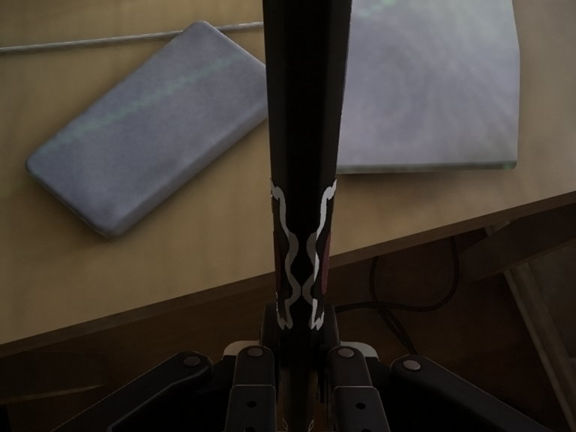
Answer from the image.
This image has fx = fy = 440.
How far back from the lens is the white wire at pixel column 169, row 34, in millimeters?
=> It's 226 millimeters away.
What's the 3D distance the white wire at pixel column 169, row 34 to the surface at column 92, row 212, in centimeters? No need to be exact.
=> Roughly 10 centimeters in a straight line.
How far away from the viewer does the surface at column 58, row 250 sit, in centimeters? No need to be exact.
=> Its depth is about 19 centimeters.
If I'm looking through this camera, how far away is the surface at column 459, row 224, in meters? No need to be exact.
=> Maybe 0.20 meters.
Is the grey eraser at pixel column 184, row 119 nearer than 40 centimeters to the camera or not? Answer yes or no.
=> yes
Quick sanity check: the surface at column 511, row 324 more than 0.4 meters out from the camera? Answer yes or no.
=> yes
